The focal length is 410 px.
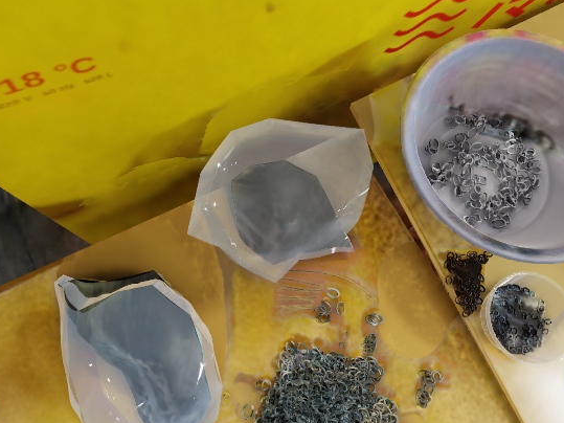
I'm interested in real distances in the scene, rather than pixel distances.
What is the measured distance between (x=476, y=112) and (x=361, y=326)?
36.1cm

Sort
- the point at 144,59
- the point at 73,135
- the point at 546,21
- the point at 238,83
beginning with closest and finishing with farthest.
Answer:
the point at 144,59
the point at 73,135
the point at 238,83
the point at 546,21

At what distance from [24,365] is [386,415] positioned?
46.7 centimetres

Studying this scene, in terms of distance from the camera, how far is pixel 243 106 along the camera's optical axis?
24.02 inches

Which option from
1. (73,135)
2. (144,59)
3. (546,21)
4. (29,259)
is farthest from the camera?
(29,259)

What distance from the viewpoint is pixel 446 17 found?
2.078 ft

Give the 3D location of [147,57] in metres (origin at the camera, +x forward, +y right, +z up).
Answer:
(0.448, -0.142, 0.162)

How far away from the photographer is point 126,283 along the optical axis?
1.646 ft

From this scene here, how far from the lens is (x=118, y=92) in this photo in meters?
0.476

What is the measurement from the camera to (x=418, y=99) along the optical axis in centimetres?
50.5

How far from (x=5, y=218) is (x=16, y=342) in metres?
0.687

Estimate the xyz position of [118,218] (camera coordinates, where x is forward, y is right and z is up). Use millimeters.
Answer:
(761, -298, -15)

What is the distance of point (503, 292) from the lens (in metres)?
0.536

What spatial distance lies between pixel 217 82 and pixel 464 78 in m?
0.337

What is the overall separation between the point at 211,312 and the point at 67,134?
0.284 m

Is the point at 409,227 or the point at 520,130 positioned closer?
the point at 520,130

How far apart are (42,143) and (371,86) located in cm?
51.6

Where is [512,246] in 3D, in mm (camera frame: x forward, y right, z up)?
(453, 257, -40)

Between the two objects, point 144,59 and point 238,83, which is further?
point 238,83

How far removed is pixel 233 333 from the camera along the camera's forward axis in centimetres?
54.7

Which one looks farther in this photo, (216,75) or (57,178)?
(57,178)

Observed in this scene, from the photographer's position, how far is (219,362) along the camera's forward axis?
53.4cm

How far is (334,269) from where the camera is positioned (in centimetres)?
58.2
